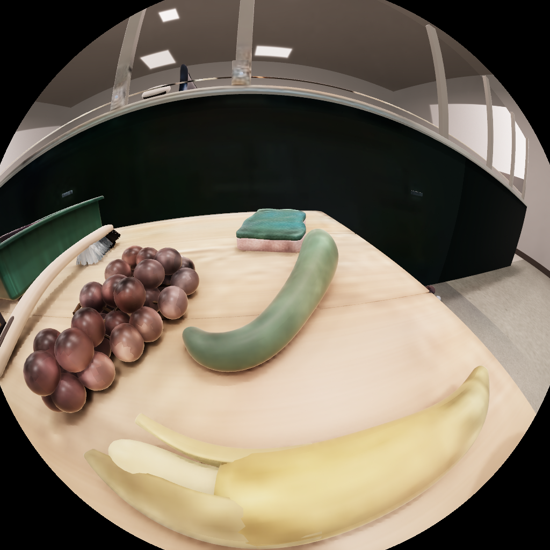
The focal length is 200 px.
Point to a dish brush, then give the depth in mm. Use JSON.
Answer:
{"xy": [91, 247], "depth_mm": 181}

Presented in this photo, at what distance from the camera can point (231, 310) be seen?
12.8 centimetres

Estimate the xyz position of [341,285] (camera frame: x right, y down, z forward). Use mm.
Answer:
(52, 8, 153)

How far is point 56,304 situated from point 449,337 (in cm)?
32.9

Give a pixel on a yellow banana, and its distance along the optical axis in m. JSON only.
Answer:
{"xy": [430, 444], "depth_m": 0.029}

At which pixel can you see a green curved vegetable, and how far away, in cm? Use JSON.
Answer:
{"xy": [288, 316], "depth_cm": 9.5}

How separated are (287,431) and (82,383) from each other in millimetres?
95

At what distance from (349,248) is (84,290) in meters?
0.241

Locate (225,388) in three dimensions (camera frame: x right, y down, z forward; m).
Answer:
(-0.022, 0.050, 0.079)

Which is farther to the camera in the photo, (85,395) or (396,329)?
(396,329)

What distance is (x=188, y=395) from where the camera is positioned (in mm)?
74

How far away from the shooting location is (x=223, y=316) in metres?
0.122

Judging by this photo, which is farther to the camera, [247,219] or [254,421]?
[247,219]

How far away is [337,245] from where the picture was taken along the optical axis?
0.747 ft

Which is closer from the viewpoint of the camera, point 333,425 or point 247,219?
point 333,425

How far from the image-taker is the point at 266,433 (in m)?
0.062

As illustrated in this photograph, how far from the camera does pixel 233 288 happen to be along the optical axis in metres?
0.149

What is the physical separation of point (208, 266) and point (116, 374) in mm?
123

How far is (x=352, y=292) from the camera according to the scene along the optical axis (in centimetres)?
14.5

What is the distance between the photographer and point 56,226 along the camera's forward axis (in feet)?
0.574
